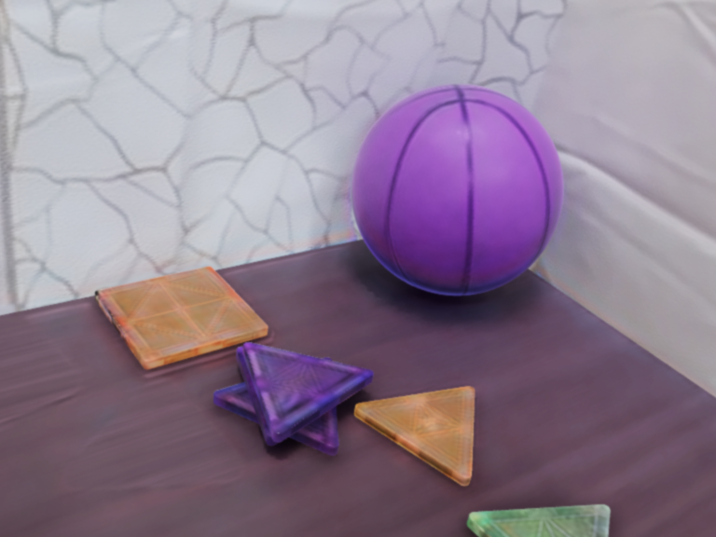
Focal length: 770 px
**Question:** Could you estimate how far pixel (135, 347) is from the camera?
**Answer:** It's 0.419m away.

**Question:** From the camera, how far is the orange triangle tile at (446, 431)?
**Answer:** I'd say 0.394m.

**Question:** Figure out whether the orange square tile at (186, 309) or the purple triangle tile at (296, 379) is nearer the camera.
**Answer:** The purple triangle tile, it seems.

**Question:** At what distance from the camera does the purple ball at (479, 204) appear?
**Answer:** The camera is 0.435m from the purple ball at (479, 204).

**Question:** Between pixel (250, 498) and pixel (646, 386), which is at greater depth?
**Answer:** I think pixel (646, 386).

